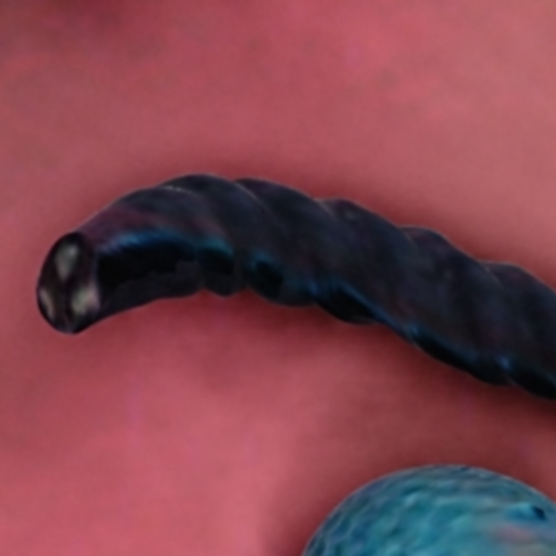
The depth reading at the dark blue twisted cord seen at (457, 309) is 112mm.
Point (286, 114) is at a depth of 127mm.
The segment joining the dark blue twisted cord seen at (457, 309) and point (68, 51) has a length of 65mm.
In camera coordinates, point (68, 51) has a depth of 127mm.
